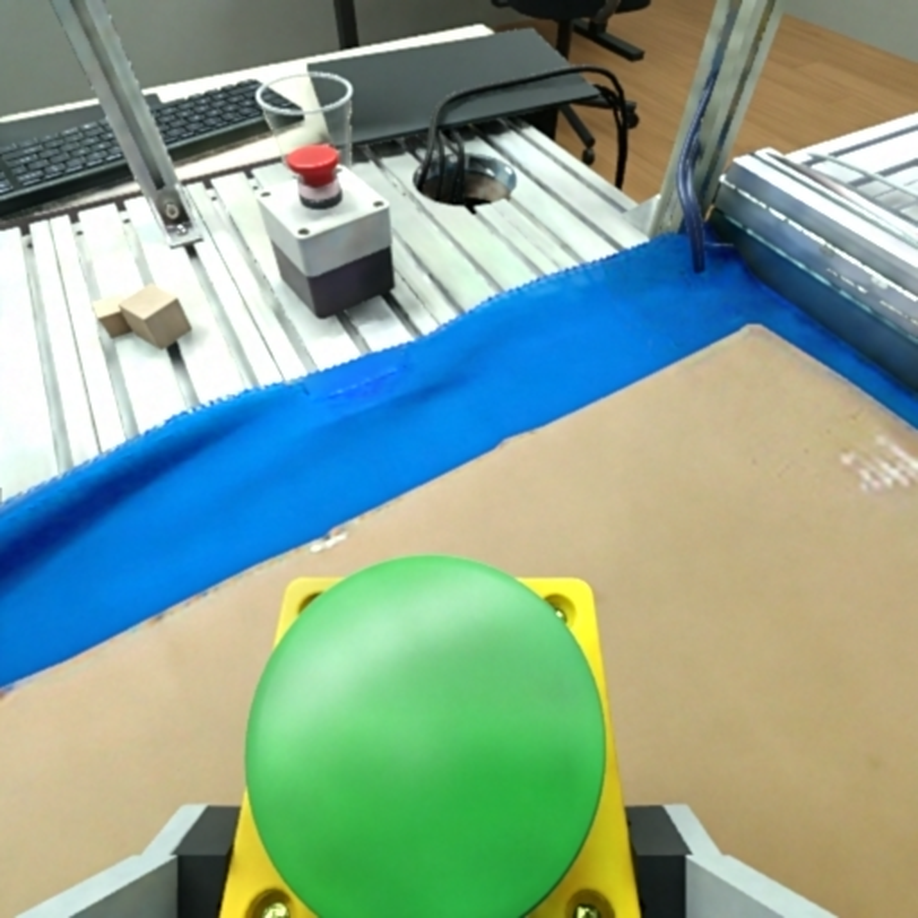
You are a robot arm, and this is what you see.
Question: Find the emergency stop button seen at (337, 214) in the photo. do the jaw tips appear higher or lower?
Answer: Lower

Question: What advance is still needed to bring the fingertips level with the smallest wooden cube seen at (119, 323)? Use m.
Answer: Around 0.289 m

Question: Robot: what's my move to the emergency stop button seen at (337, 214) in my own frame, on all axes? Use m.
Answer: Left: 0.078 m; up: 0.246 m; forward: 0.268 m

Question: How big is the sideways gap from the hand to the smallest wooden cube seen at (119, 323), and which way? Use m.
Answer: Left: 0.238 m

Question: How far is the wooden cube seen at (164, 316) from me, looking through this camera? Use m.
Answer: Around 0.393 m

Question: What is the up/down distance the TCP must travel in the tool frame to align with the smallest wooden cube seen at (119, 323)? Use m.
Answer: Up: 0.177 m

